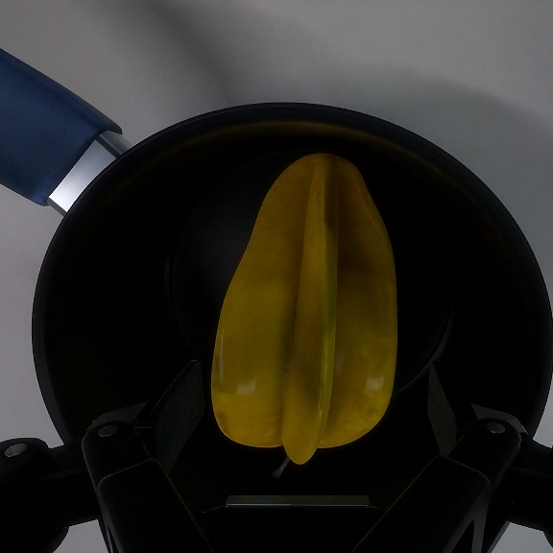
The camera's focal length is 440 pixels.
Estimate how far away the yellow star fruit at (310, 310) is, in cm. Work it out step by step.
Physical size ≈ 12.0 cm
Edges: (292, 460), (330, 153)
Size in pixels = √((330 - 292)² + (460 - 153)²) = 309 px
Depth = focal length · physical size / size in pixels = 440 · 12.0 / 309 = 17.1 cm
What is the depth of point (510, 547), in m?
0.280
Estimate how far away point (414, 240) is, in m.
0.221
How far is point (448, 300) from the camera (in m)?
0.230
